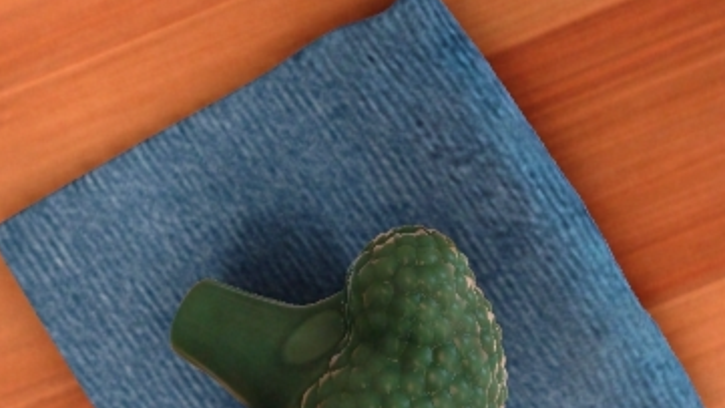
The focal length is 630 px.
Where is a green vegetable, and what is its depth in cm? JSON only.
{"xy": [356, 398], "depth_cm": 7.9}
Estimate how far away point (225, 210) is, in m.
0.121
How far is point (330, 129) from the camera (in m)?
0.121
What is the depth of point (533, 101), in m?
0.126
